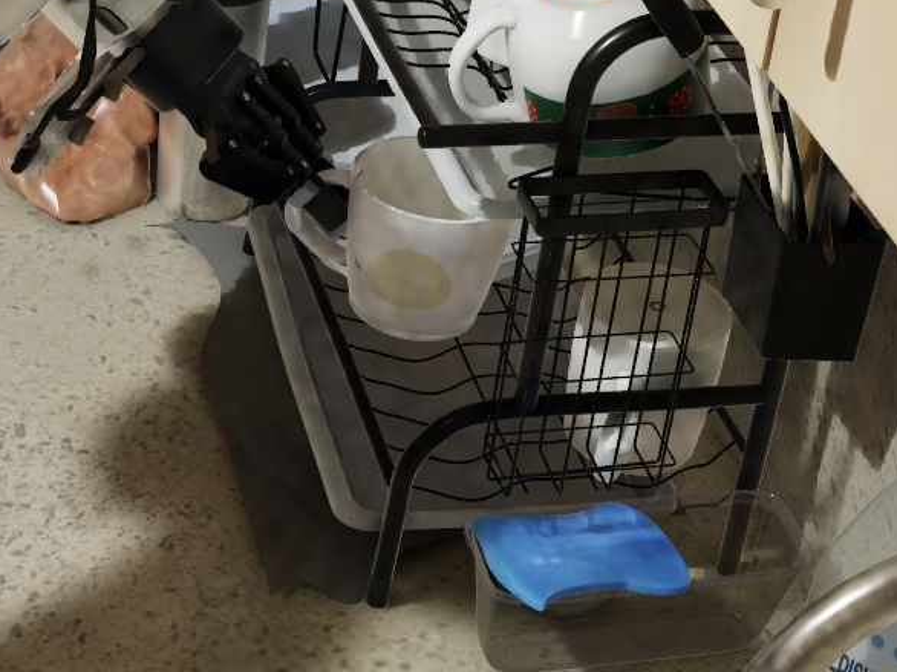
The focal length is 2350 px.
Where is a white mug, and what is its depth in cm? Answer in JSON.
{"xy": [435, 264], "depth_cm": 145.2}
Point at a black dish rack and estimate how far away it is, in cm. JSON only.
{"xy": [796, 305], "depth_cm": 131.1}
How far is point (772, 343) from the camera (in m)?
1.324
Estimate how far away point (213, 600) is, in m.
1.446
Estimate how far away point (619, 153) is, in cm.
135.3
